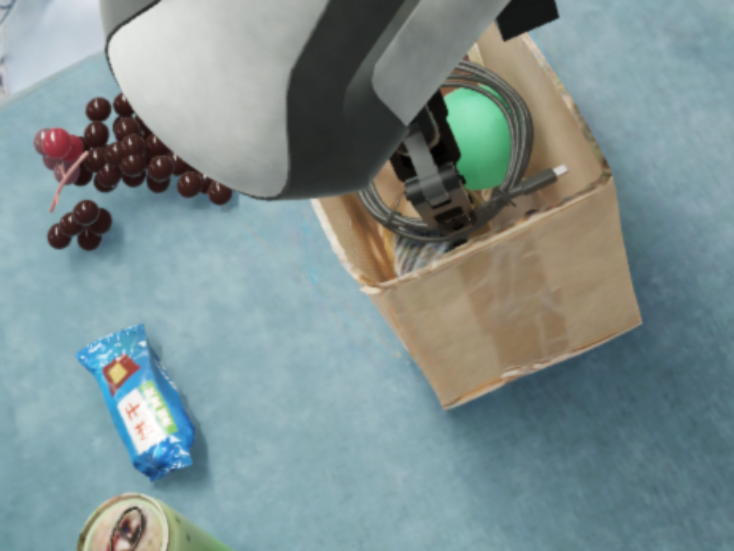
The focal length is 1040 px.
viewer distance to the spot at pixel column 409, row 207: 66cm
viewer distance to the blue cookie packet @ column 126, row 388: 68cm
the dark grapes @ column 148, row 154 distance from lens: 77cm
depth offset the green drink can @ column 142, row 542 relative to the spot at pixel column 181, row 34: 27cm
the grey cable @ column 526, row 131 camera range: 61cm
estimated 3D distance, the dark grapes @ column 148, row 154 to the green drink can @ column 142, row 542: 34cm
distance from camera to the spot at pixel column 405, row 91: 28cm
